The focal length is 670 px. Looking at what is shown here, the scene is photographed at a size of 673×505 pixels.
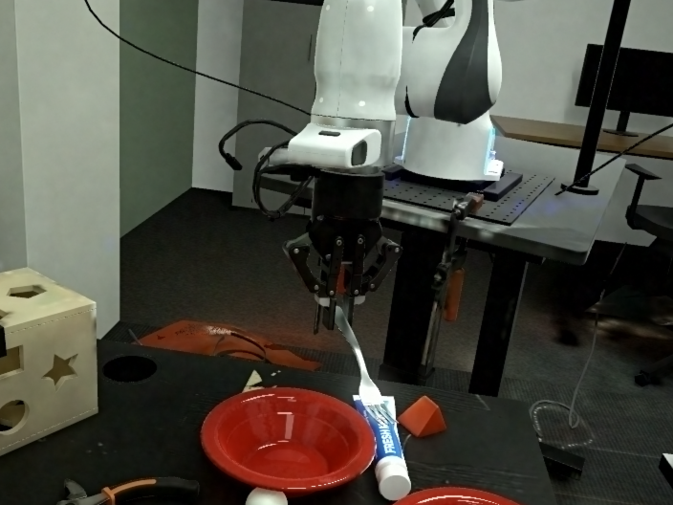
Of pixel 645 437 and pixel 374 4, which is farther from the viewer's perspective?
pixel 645 437

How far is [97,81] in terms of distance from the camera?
2131mm

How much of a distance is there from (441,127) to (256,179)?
17.50 inches

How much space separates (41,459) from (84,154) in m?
1.588

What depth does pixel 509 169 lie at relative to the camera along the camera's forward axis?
1376 mm

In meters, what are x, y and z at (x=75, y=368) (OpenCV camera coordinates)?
(-0.284, 0.126, 0.731)

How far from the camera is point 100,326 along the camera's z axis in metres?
2.416

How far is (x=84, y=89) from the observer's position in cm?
204.8

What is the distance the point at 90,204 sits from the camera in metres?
2.195

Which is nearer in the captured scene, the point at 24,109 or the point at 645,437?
the point at 24,109

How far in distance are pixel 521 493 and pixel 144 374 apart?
1.660 feet

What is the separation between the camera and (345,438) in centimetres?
72.4

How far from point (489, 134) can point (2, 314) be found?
29.85 inches

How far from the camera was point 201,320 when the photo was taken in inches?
104.82

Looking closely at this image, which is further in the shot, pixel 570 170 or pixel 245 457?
pixel 570 170

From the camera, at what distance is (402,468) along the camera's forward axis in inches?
26.94

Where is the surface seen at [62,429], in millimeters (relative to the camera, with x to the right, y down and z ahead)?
(-301, 195, 738)
